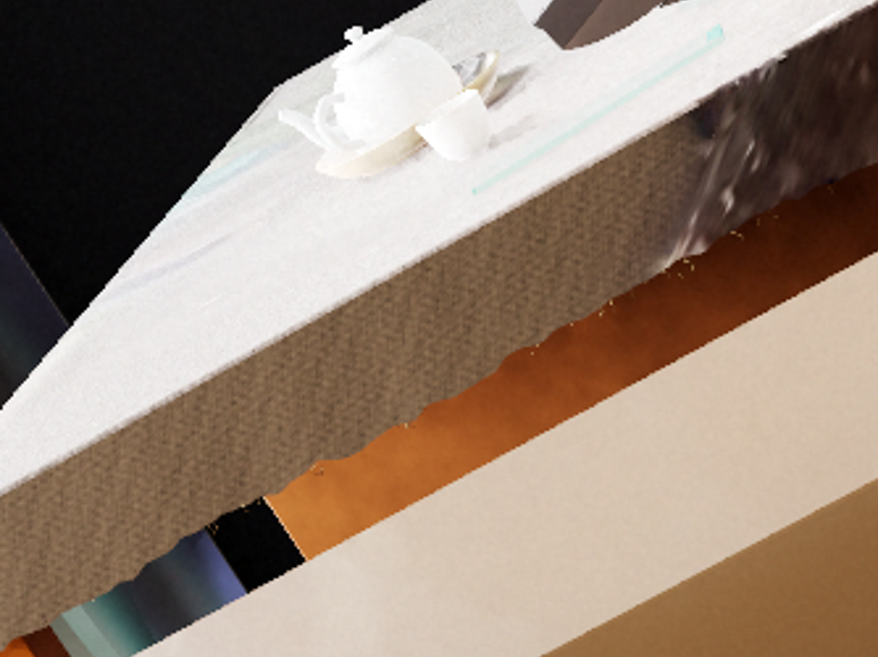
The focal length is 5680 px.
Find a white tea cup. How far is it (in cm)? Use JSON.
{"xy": [442, 127], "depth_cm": 464.8}
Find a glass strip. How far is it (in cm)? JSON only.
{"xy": [624, 93], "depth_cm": 448.3}
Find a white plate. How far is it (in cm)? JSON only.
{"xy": [343, 158], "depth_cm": 493.9}
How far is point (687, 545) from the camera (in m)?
2.71
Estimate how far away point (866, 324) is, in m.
2.91
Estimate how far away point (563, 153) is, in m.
4.43
